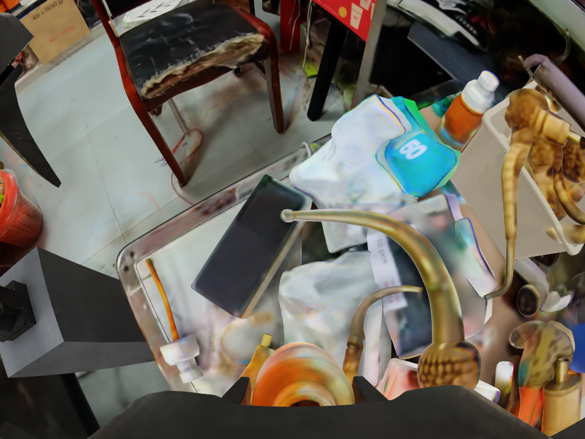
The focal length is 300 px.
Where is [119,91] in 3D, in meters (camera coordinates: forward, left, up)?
(1.265, 0.874, 0.644)

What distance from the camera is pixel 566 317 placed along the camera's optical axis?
259mm

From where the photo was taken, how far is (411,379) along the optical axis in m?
0.213

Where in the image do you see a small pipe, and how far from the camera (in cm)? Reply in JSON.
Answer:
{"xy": [359, 334], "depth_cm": 24.1}

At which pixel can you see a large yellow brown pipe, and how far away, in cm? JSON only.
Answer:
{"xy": [450, 359], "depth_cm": 18.9}

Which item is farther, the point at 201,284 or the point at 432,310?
the point at 201,284

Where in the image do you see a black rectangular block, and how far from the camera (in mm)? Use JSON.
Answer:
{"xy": [259, 253], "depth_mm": 266}

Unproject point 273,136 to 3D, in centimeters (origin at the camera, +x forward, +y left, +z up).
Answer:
(115.1, 7.2, 32.4)

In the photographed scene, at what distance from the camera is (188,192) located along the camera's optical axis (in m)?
1.065

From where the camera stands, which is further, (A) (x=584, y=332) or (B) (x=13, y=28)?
(A) (x=584, y=332)

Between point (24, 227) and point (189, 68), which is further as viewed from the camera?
point (24, 227)

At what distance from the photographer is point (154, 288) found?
30.0cm

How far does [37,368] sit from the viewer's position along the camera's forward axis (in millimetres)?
283

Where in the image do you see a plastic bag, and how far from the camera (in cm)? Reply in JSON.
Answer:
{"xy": [360, 166], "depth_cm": 27.4}

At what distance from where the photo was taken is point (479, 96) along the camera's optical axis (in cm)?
26.5

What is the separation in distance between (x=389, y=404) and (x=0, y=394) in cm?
90.2

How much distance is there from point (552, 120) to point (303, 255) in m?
0.292

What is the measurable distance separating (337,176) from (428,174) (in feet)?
0.324

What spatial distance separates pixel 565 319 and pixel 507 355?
0.336 feet

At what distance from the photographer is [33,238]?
964 millimetres

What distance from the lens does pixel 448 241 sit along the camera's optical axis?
25.8 cm

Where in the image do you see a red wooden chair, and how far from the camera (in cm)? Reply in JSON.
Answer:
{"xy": [148, 78], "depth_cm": 67.6}
